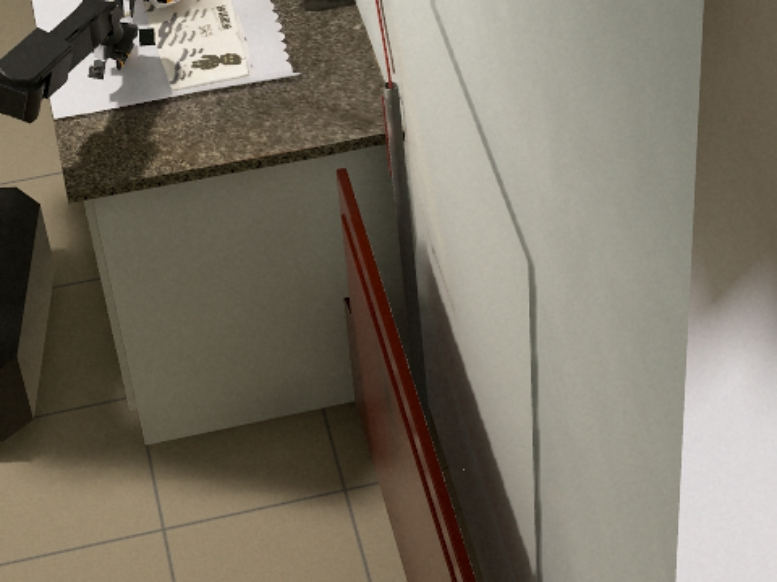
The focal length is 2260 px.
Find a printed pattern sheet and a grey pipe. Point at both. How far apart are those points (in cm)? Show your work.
Printed pattern sheet: pixel (204, 55), depth ≈ 470.2 cm
Grey pipe: pixel (411, 301), depth ≈ 479.3 cm
Difference across the image ≈ 66.7 cm
Depth difference = 479.3 - 470.2 = 9.1 cm
Distance = √(difference across the image² + depth difference²) = √(66.7² + 9.1²) = 67.3 cm
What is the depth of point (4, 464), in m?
5.013
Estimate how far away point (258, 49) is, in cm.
471.5
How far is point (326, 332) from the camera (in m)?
4.938
